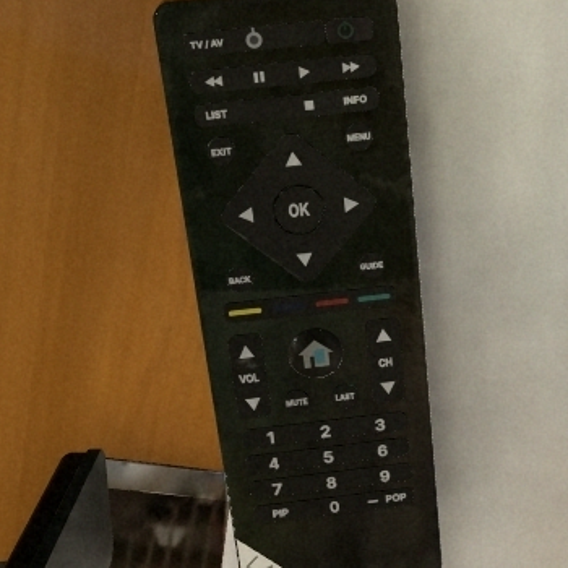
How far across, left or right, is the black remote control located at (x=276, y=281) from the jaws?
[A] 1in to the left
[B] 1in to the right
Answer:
[A] 1in to the left
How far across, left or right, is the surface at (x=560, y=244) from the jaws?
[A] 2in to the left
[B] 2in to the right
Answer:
[B] 2in to the right
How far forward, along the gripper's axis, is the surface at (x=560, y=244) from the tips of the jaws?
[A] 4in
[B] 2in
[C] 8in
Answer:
[A] 4in
